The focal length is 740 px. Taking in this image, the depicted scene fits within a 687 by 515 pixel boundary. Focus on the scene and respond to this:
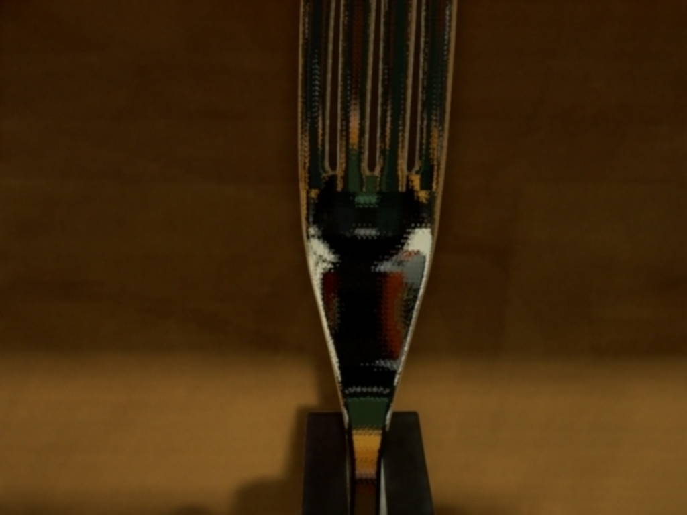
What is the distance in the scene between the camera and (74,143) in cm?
14.1

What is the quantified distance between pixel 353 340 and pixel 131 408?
76mm

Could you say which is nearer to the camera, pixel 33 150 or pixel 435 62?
pixel 435 62

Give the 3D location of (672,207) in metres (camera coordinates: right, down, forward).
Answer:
(0.065, -0.010, 0.146)

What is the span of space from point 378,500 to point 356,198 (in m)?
0.053

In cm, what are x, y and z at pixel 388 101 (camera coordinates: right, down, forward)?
(0.6, -2.1, 10.1)

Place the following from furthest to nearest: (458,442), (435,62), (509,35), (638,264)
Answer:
(458,442) > (638,264) > (509,35) > (435,62)

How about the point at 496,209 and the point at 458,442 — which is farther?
the point at 458,442

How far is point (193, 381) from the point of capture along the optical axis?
166 millimetres

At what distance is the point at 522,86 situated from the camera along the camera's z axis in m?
0.135

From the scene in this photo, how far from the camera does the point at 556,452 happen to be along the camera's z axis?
17.5 centimetres

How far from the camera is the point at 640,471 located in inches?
6.97

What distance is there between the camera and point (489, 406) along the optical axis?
168 mm

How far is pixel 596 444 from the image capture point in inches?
6.83

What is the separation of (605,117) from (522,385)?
2.45 inches

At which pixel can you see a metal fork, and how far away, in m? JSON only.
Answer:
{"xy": [358, 208], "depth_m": 0.113}

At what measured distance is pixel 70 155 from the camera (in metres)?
0.142

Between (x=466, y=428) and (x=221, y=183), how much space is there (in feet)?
0.262
